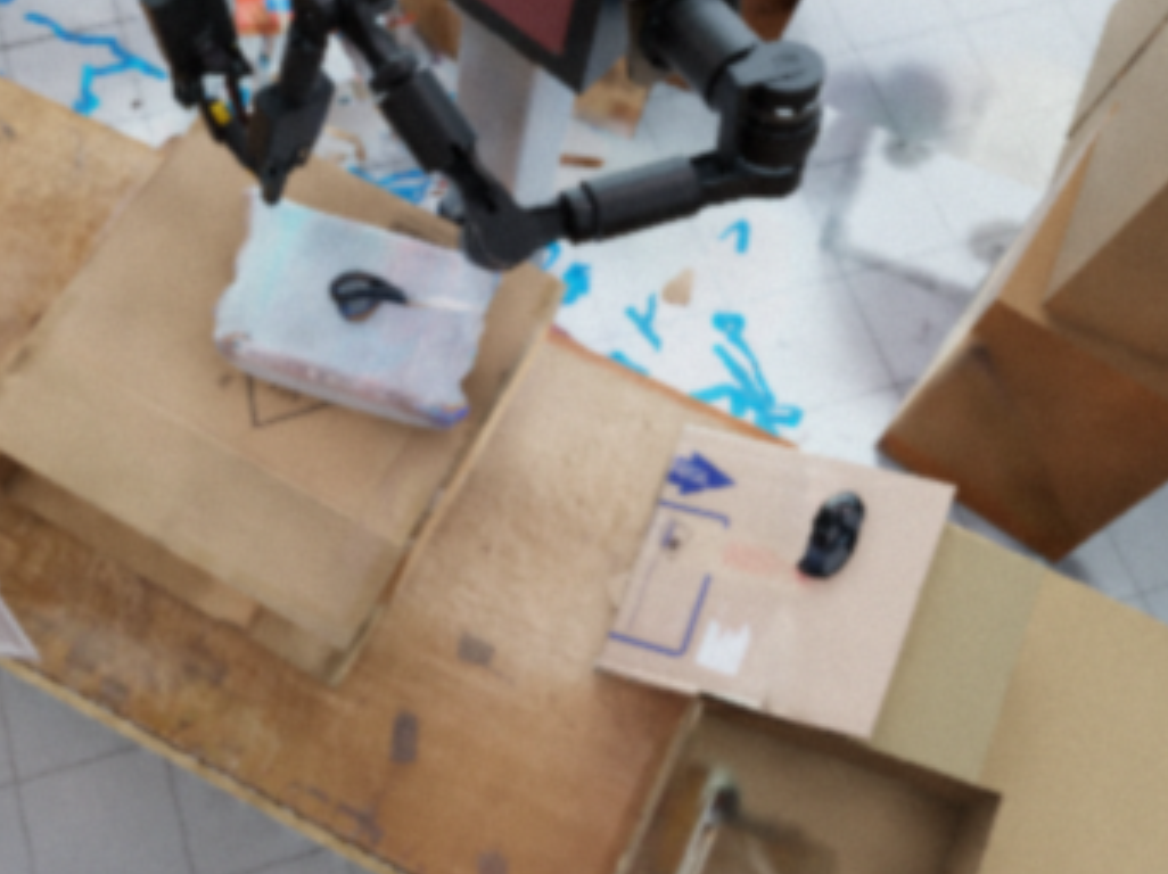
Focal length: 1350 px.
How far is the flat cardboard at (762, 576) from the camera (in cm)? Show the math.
Real size ≈ 38.2 cm
Edges: (642, 546), (911, 613)
Apparent size = sqrt((911 - 642)^2 + (613 - 546)^2) = 277 px
Distance = focal length * real size / apparent size = 1350 * 38.2 / 277 = 186.2 cm
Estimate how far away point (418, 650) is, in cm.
195.6
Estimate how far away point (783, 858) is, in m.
1.849
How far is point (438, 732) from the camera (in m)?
1.910
